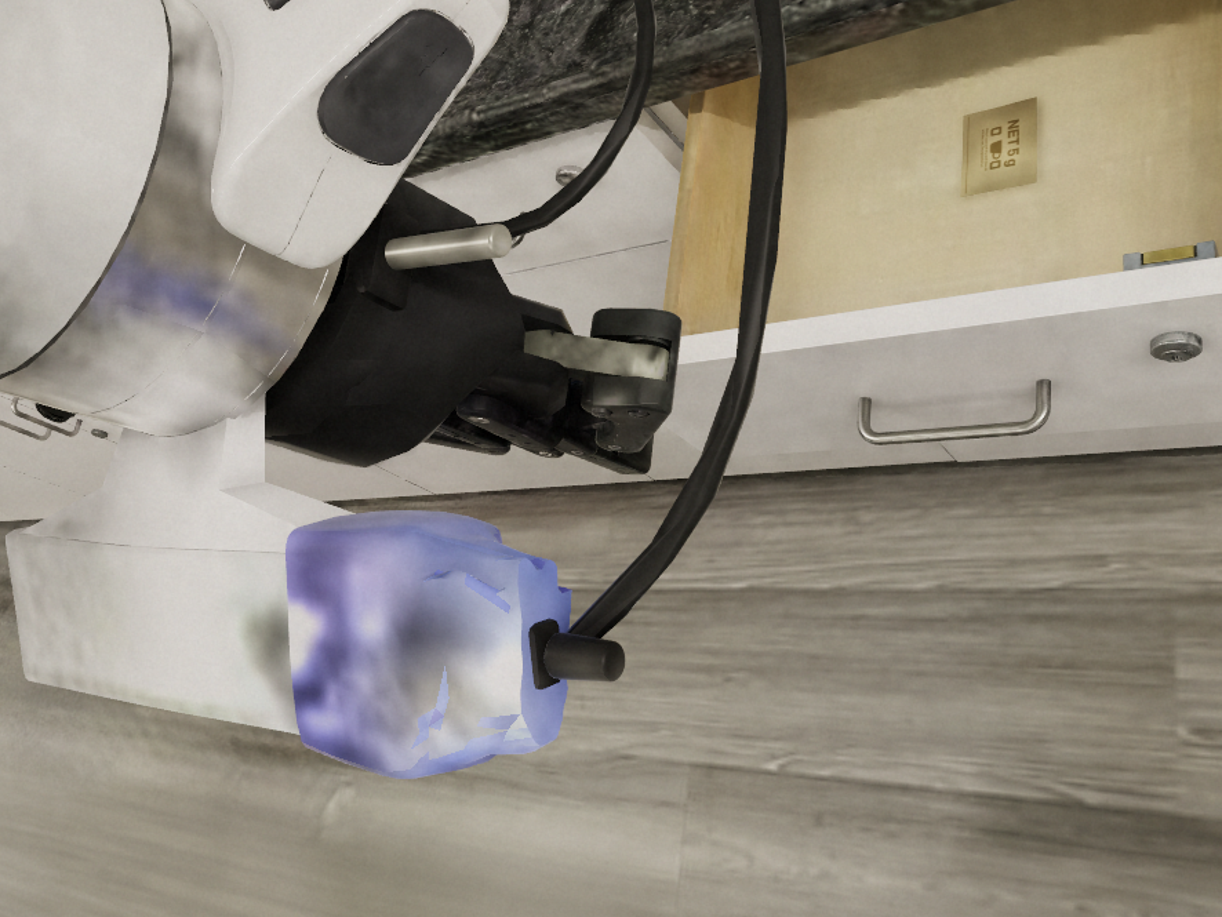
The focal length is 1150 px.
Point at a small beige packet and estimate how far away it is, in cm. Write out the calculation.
Location: (1000, 146)
Edges: (962, 146), (1036, 146)
Apparent span = 1036 - 962 = 74 px
True span ~ 4.6 cm
Depth = focal length * true span / apparent span = 1150 * 4.6 / 74 = 71.5 cm
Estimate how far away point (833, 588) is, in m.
1.465
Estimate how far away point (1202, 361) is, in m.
0.587
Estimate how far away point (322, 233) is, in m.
0.223
